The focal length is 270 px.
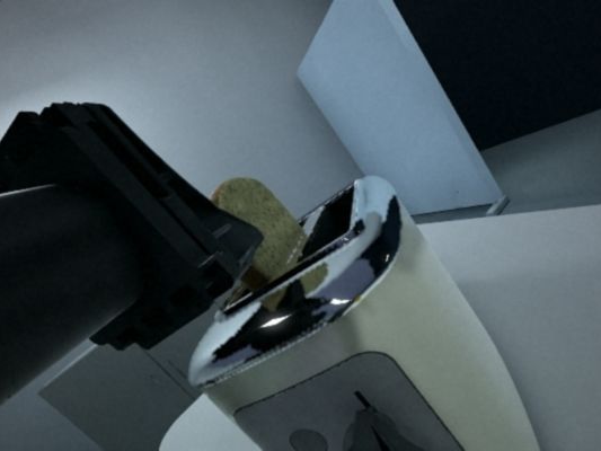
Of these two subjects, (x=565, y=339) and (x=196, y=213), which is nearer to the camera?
(x=196, y=213)

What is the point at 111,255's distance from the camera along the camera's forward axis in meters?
0.100

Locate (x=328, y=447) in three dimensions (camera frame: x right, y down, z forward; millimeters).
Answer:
(14, 106, 129)

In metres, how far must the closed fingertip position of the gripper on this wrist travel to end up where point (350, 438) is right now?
0.014

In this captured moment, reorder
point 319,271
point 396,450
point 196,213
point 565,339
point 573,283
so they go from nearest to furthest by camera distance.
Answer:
point 396,450 → point 319,271 → point 196,213 → point 565,339 → point 573,283

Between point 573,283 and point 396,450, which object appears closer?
point 396,450

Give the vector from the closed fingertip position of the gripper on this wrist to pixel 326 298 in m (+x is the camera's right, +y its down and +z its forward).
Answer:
(-0.012, -0.045, 0.009)

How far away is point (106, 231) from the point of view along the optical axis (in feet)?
0.333

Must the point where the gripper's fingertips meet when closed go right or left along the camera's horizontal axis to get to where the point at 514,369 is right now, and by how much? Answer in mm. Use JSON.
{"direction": "right", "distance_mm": 147}

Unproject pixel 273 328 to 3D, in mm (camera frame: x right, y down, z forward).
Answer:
(-11, 45, 120)

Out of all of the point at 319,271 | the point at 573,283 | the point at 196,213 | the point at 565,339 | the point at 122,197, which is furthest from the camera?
the point at 573,283

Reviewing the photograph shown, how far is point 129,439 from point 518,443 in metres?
1.893

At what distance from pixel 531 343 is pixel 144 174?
0.973 ft

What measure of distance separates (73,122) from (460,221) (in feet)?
1.598

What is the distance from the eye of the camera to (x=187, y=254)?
0.111 meters

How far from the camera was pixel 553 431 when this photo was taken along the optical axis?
0.519 ft

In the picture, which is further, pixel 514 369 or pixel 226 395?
pixel 514 369

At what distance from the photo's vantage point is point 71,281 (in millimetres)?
87

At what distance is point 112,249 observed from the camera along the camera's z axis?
0.101 meters

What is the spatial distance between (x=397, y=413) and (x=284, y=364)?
54 millimetres

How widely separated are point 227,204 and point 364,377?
0.141 metres

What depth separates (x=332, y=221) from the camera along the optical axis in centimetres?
28.3

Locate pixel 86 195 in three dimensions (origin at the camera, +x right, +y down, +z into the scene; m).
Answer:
(-0.077, -0.011, 0.106)

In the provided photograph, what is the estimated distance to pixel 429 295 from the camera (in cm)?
12.4

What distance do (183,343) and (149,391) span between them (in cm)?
26.8

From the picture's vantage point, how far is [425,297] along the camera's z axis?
122 mm

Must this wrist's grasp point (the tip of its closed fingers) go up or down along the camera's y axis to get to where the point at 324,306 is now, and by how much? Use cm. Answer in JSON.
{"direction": "up", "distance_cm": 4.2}
